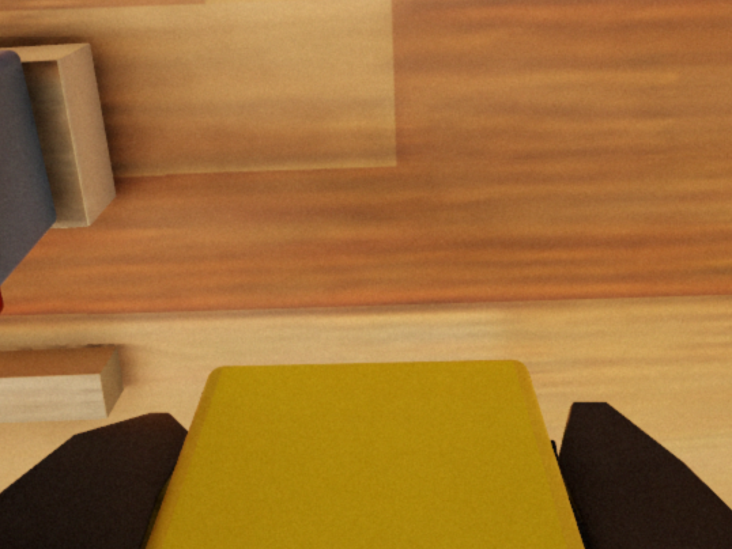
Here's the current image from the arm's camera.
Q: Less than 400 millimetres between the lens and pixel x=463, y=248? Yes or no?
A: yes
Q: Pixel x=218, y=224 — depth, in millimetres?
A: Roughly 155 millimetres from the viewpoint.
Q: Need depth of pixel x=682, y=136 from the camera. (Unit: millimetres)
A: Its depth is about 146 millimetres.
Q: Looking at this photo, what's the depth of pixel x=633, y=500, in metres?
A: About 0.06 metres from the camera.
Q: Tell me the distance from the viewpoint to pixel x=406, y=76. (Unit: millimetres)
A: Close to 142 millimetres.
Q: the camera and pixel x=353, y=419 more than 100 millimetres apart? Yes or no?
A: no
